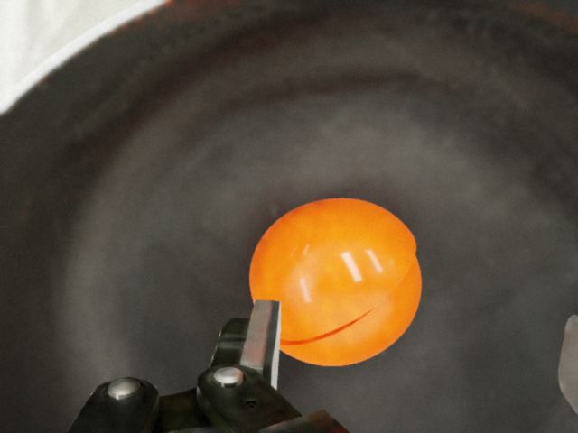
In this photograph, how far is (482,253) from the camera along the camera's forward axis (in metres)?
0.230

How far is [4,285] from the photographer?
19.6cm

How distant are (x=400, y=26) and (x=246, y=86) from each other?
0.055 m

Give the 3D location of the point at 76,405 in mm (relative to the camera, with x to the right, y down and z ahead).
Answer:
(-82, 73, 238)

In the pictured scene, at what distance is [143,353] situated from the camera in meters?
0.249

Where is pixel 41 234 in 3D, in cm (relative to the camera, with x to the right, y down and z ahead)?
(-8.3, 0.6, 20.8)

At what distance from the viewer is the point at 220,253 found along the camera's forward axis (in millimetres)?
235

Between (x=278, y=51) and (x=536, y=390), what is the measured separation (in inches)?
6.47

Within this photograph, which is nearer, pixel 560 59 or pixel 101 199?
pixel 560 59

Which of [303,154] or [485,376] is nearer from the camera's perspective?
[303,154]

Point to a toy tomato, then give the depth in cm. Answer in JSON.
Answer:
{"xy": [345, 262], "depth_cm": 18.2}

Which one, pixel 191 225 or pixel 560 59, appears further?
pixel 191 225

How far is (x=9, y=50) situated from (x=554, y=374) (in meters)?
0.945

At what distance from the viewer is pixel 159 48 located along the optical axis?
0.171m

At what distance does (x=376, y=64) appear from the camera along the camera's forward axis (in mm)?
211

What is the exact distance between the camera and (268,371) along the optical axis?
0.406 feet

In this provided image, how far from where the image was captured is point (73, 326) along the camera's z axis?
0.770 feet

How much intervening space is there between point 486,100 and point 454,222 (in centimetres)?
4.5
